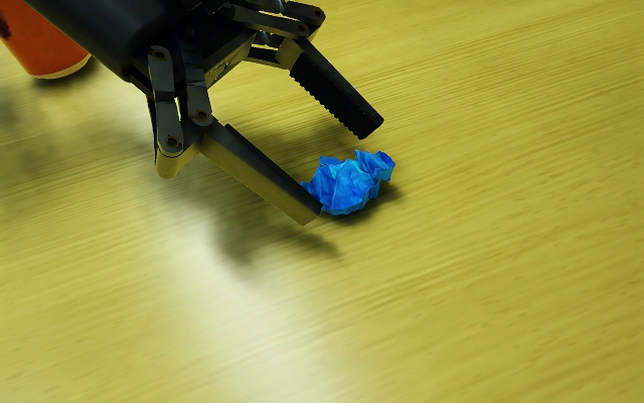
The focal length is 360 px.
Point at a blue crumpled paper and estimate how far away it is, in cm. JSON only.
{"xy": [331, 182], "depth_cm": 21.1}
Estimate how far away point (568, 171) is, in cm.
22.0
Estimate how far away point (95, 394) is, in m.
0.166
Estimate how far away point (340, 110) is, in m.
0.226
